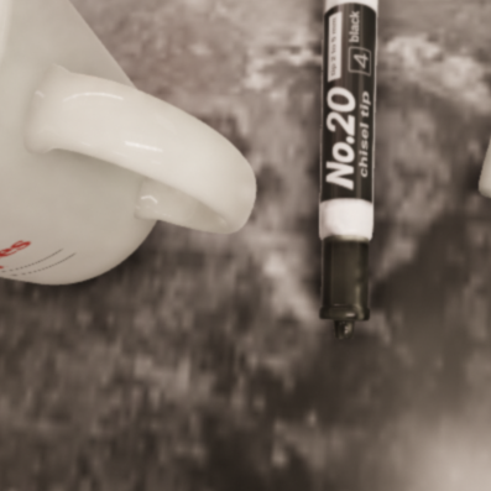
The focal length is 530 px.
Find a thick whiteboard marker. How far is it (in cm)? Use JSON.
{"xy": [345, 203], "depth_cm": 16.3}
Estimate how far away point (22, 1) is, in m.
0.097
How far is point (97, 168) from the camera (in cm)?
13.5
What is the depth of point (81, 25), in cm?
12.6
